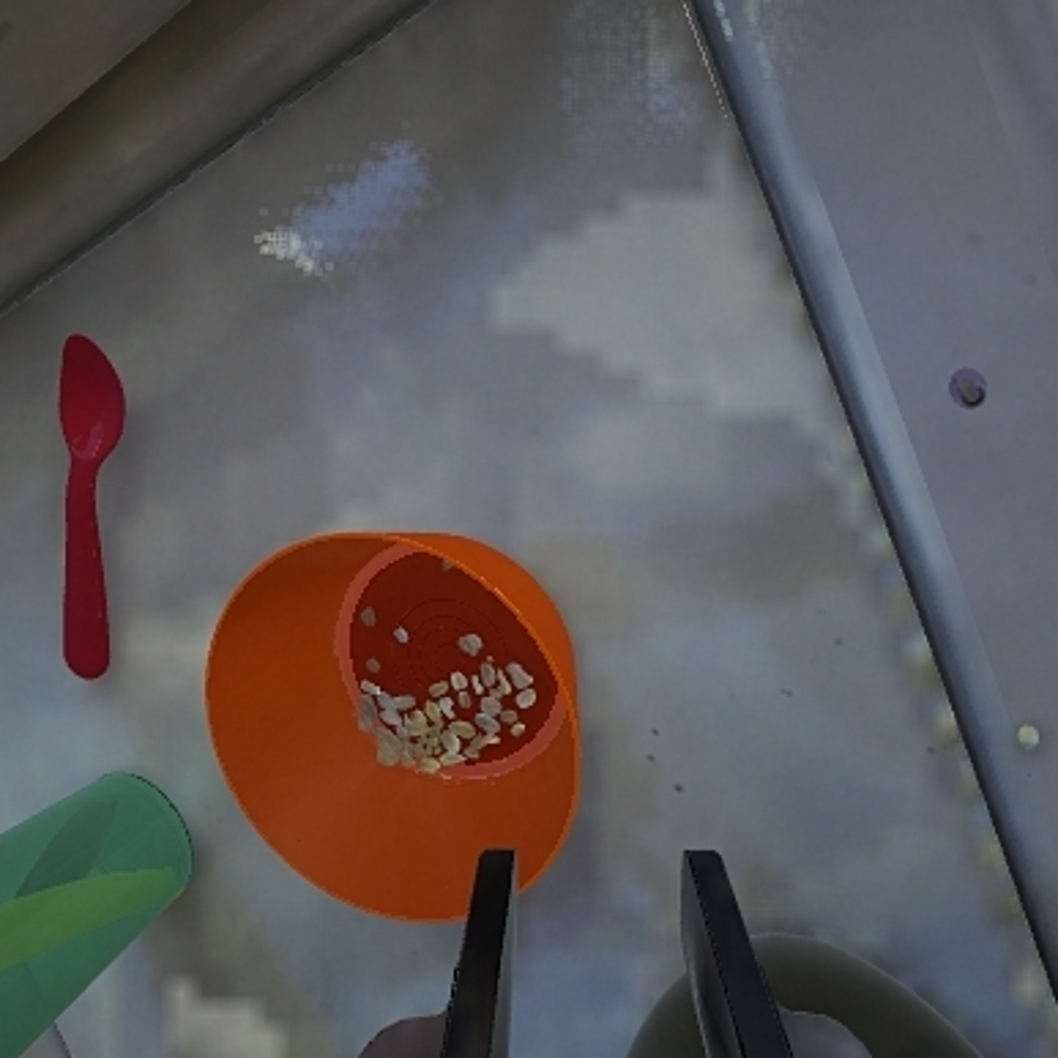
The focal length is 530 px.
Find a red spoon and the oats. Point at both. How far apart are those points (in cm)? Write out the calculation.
Red spoon: at (83, 370), depth ~ 21.8 cm
Oats: at (460, 728), depth ~ 19.7 cm
Difference across the image ~ 20.9 cm
Depth difference = 21.8 - 19.7 = 2.1 cm
Straight-line distance = sqrt(difference across the image**2 + depth difference**2) = sqrt(20.9**2 + 2.1**2) = 21.0 cm
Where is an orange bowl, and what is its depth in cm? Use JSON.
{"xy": [310, 602], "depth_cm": 18.9}
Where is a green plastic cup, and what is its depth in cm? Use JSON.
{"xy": [45, 936], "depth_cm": 19.1}
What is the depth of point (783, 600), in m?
0.170
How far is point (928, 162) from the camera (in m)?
0.146
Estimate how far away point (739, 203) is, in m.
0.158
